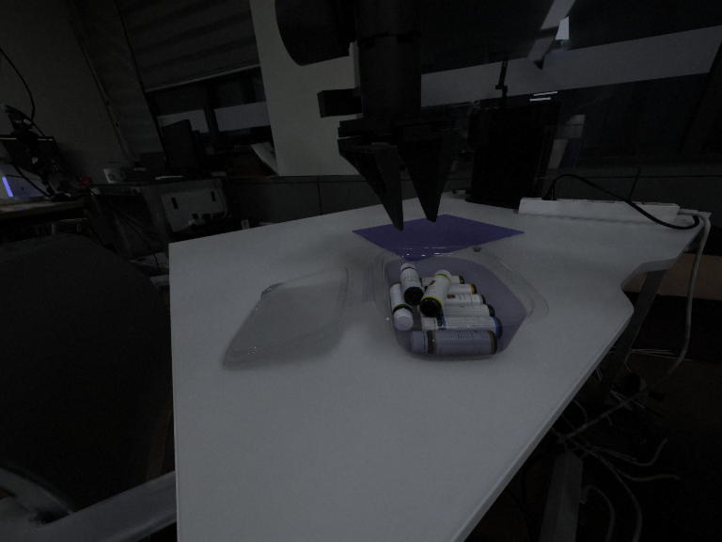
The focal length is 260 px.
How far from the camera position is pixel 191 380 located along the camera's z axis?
0.247 metres

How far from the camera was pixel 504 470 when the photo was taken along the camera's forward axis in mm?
164

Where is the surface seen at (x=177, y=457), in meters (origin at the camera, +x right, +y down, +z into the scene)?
(-0.131, 0.133, 0.182)

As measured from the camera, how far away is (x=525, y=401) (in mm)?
208

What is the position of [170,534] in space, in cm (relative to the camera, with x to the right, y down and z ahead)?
(-26.7, 37.0, 36.0)

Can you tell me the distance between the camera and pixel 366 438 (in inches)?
7.38

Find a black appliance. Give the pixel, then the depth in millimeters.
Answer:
(506, 146), 828 millimeters

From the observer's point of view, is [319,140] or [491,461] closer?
[491,461]

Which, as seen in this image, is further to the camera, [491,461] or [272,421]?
[272,421]

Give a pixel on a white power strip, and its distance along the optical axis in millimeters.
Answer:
[578, 206], 692 millimeters

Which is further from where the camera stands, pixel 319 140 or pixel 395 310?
pixel 319 140

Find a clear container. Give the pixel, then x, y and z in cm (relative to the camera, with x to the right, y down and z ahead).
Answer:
(310, 297), at (-6.0, 3.2, 30.8)

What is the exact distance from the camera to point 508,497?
75.1 cm

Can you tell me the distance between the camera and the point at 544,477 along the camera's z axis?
2.593ft

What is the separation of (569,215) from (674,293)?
1.992ft

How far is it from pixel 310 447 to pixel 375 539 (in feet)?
0.216

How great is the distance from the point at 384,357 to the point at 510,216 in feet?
2.267

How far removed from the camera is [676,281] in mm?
928

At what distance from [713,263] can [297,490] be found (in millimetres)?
1556

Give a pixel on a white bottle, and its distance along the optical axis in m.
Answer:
(409, 283), 0.307 m

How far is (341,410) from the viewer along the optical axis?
209 mm
